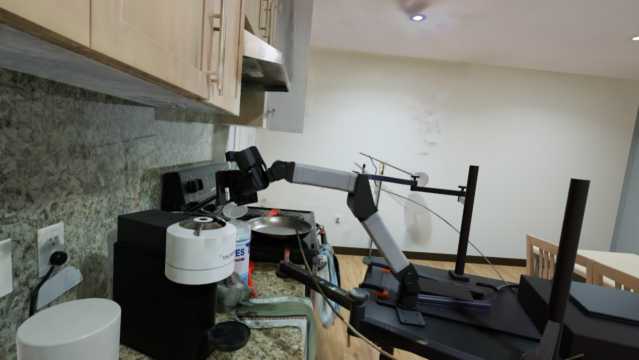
Camera distance of the black appliance near (179, 291)?
A. 135.0 cm
B. 61.7 cm
C. 91.2 cm
B.
Is it the case that the spot at (60, 149) is closer to the camera than the spot at (264, 50)?
A. Yes
B. No
A.
Is the spot at (83, 281) nearer the camera than the spot at (450, 292), or is it the reverse?
A. the spot at (450, 292)
B. the spot at (83, 281)
B.
Camera distance of the spot at (452, 308)?
A. 43.0 cm
B. 204.0 cm
C. 93.7 cm
C.
Compute the depth of the spot at (617, 296) in camera coordinates.
A. 18.3 cm
B. 91.3 cm
C. 53.4 cm
D. 31.2 cm
B.
I want to know how far the spot at (307, 343) is from the camera.
A. 88.1 cm
B. 56.3 cm
A.
In the actual world, the black appliance near (179, 291) is how far from the spot at (452, 308)?
A. 46.1 cm
B. 136.4 cm
C. 79.2 cm
D. 234.7 cm
C.
Between the spot at (617, 296) and the spot at (307, 343), what's the distance?
A. 49.6 cm
B. 95.1 cm
B.
